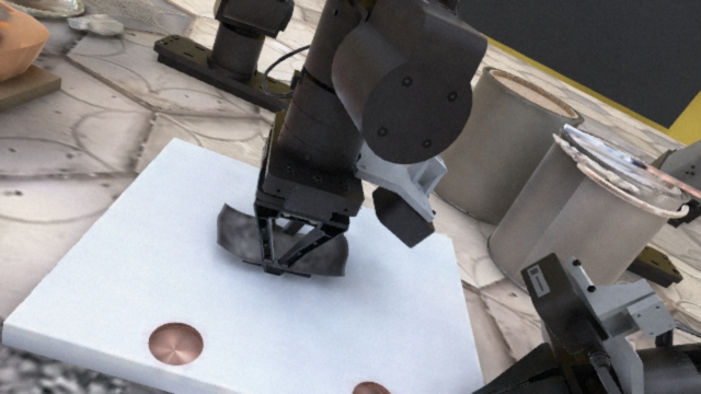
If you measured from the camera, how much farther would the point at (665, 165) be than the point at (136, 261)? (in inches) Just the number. 11.3
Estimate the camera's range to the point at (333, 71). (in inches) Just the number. 10.4
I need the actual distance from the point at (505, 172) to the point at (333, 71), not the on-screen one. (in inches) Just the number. 15.7
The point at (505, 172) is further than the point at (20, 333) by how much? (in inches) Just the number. 13.3
